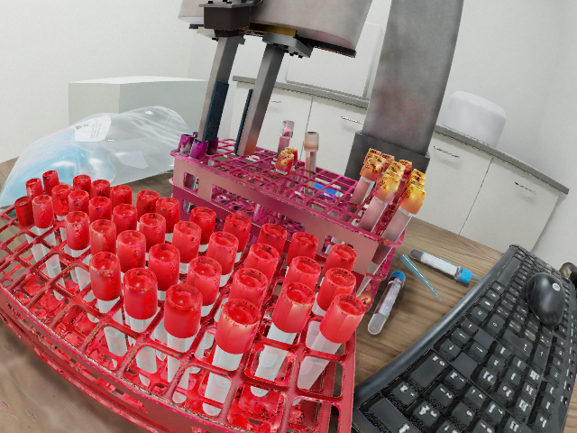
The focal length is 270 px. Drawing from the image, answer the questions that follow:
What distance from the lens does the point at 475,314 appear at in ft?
0.630

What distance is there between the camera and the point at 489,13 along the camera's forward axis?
1037mm

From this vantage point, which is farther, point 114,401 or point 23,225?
point 23,225

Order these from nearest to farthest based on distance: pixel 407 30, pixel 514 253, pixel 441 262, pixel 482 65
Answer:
pixel 441 262 → pixel 514 253 → pixel 407 30 → pixel 482 65

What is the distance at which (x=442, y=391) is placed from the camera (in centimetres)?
12.5

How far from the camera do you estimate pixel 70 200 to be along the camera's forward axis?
12.4 cm

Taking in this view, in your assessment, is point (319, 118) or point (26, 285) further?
point (319, 118)

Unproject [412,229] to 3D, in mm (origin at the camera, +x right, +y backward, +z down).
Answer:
(182, -372, 19)

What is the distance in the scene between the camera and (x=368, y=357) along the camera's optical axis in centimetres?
17.5

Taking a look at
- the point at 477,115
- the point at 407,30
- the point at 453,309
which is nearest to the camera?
the point at 453,309

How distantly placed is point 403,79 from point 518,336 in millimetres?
397

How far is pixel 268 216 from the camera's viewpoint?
0.264 m

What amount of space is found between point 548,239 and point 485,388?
141.1cm

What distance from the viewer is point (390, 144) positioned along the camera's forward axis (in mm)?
426

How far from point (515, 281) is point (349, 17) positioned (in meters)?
0.336

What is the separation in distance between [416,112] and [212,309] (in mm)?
429

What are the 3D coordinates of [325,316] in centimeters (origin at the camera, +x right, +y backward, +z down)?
(1.5, -10.5, 4.0)

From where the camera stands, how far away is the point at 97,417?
9.7 centimetres

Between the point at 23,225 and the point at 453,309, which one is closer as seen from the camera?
the point at 23,225

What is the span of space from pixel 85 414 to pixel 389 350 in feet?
0.699

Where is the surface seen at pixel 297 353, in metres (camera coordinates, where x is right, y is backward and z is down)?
(0.004, -0.098, 0.054)

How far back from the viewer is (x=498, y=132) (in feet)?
3.413

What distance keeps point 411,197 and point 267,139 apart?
130.9cm
